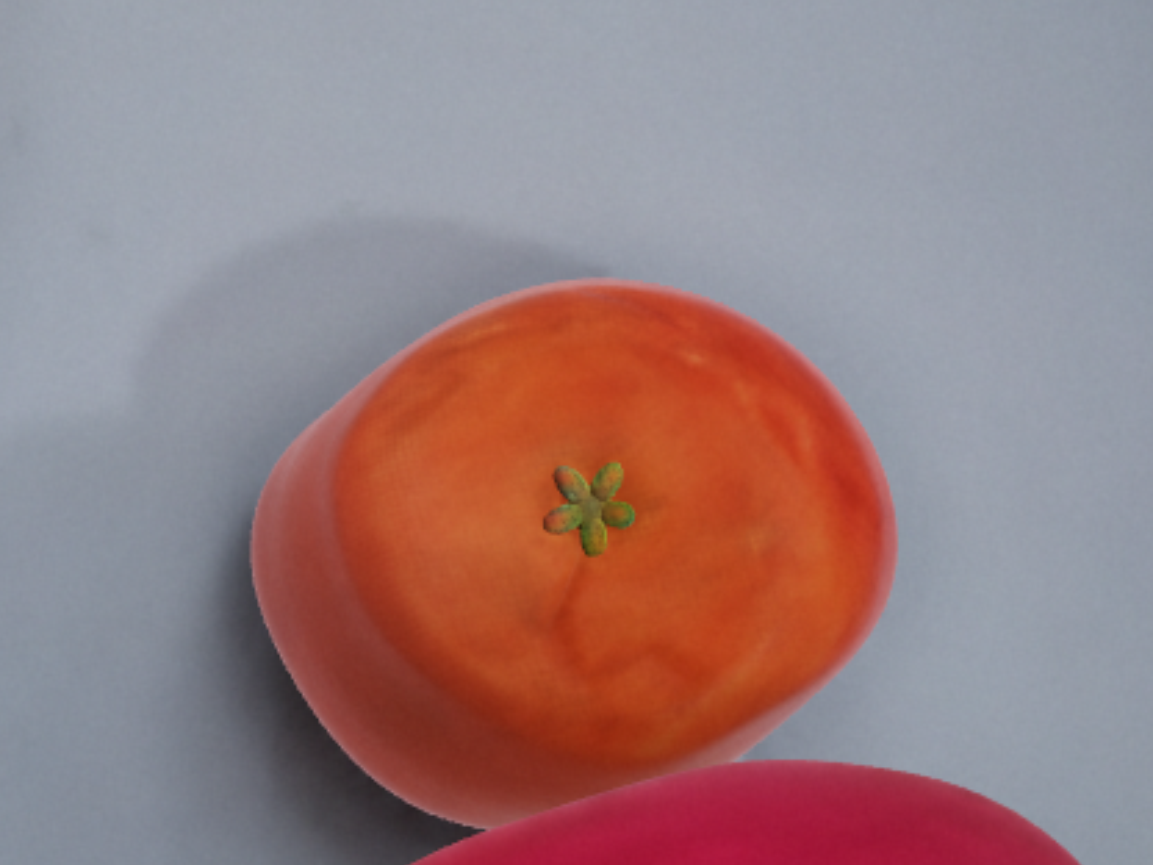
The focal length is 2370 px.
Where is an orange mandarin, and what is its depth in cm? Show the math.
Location: (525, 639)
Edge pixels: (320, 720), (831, 380)
Size in pixels = √((831 - 320)² + (720 - 380)²) = 614 px
True size ≈ 6.3 cm
Depth = focal length × true size / size in pixels = 2370 × 6.3 / 614 = 24.3 cm
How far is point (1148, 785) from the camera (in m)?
0.275
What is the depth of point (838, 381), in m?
0.281
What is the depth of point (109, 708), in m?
0.274
